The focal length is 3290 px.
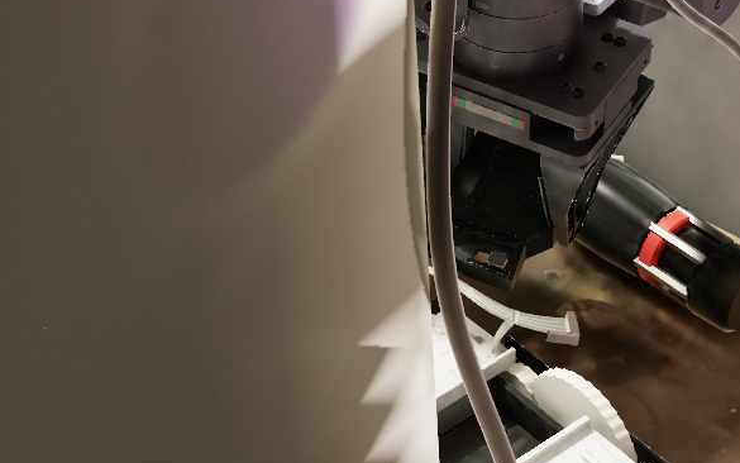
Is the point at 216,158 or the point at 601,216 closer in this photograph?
the point at 216,158

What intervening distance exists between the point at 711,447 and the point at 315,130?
1.944 feet

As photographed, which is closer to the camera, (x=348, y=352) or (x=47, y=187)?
(x=47, y=187)

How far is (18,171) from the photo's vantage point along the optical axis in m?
0.780

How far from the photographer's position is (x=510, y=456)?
1052 mm

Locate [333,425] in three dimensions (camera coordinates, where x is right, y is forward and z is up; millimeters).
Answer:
(-11, 956, -56)

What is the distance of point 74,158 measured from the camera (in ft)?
2.611

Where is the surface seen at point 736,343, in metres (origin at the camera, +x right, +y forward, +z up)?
(0.166, 1.483, -0.051)

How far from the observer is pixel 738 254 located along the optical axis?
146.8 cm

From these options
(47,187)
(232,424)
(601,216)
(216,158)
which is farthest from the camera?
(601,216)

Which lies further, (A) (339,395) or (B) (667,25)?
(B) (667,25)

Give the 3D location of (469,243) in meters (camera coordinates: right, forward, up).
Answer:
(0.043, 1.424, -0.005)

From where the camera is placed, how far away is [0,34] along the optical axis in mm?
752

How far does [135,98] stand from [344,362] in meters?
0.164

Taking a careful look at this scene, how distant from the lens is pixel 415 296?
96.3cm

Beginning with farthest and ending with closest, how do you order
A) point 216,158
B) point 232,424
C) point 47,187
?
1. point 232,424
2. point 216,158
3. point 47,187

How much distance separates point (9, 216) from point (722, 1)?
0.566 metres

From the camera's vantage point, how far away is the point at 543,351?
1481mm

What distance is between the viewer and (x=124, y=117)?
80.6 cm

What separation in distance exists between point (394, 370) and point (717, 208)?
2.030 ft

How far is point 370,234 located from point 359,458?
84 mm

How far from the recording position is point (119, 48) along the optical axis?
2.598ft

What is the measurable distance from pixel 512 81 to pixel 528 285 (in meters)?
0.173
